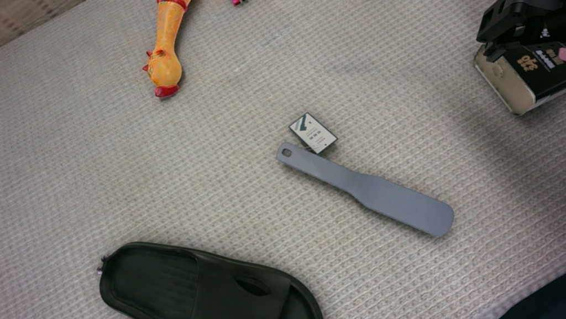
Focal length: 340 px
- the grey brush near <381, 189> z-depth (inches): 15.3
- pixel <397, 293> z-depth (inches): 14.9
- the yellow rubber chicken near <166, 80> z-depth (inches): 19.0
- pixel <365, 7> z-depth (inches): 19.8
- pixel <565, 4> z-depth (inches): 9.1
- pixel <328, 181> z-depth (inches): 15.7
